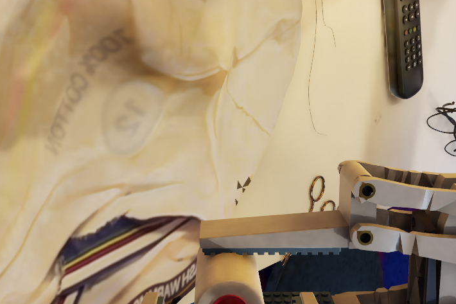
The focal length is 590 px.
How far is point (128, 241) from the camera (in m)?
0.411
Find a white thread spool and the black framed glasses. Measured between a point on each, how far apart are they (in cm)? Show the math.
White thread spool: at (239, 289), depth ≈ 20.8 cm
Black framed glasses: at (450, 118), depth ≈ 74.9 cm
Gap in the image plane ≈ 29.0 cm
Depth gap = 74.9 - 20.8 = 54.1 cm
Distance = sqrt(gap in the image plane^2 + depth gap^2) = sqrt(29.0^2 + 54.1^2) = 61.4 cm
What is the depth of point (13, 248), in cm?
32.1
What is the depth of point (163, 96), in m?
0.402
